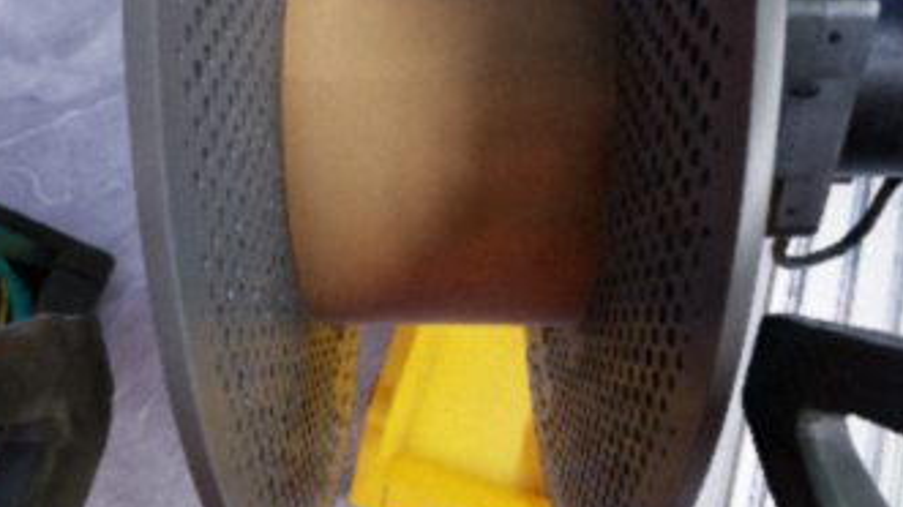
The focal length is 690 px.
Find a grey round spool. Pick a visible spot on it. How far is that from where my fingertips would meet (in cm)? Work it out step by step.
Where the fingertips would meet: pixel (430, 360), depth ≈ 9.9 cm
Grey round spool: pixel (298, 227), depth ≈ 13.1 cm
Ahead = object depth - fingertip depth = 13.1 - 9.9 = 3.2 cm
Right of the fingertips ≈ -2.6 cm
Down from the fingertips ≈ -2.2 cm
Distance = √(ahead² + right² + down²) = √(3.2² + (-2.6)² + (-2.2)²) = 4.7 cm
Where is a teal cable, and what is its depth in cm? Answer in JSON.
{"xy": [17, 290], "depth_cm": 36.8}
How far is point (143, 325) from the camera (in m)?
0.408
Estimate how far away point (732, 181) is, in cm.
7.6
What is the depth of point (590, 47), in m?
0.125
